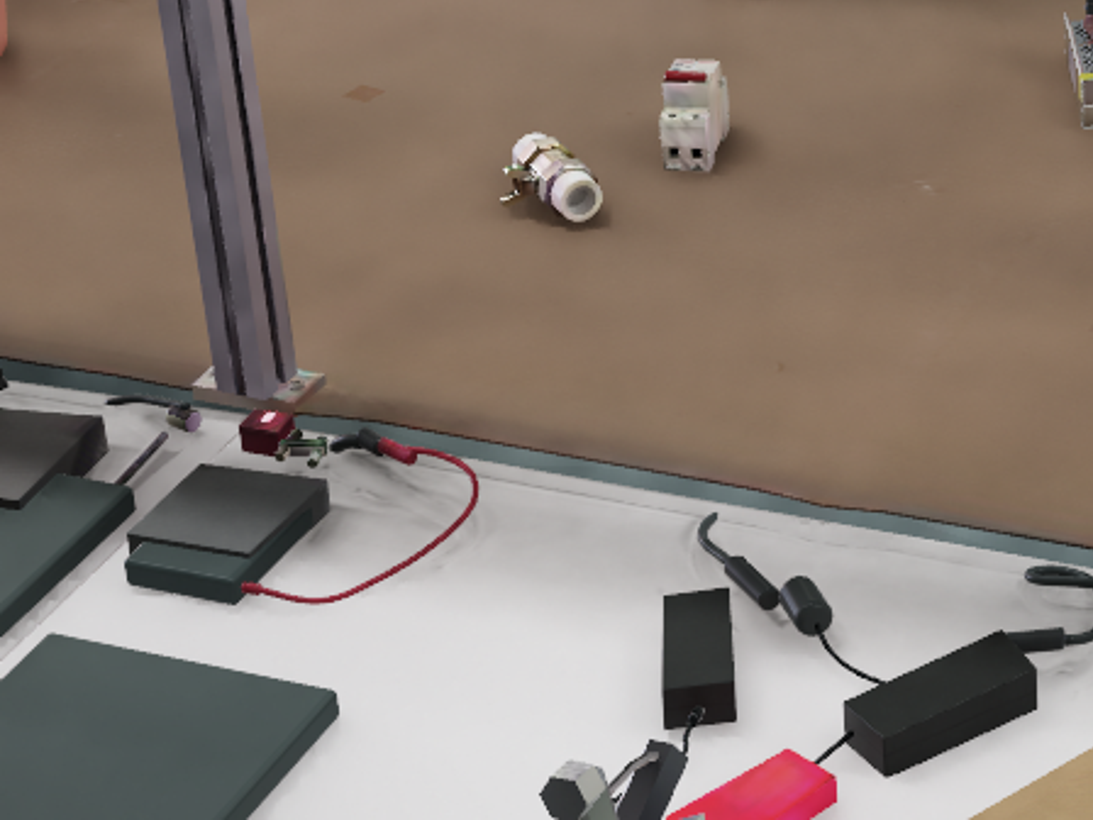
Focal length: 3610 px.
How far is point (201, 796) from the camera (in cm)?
202.4
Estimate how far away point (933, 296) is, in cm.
252.3
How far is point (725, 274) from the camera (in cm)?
256.4
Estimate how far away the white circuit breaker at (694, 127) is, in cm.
274.9
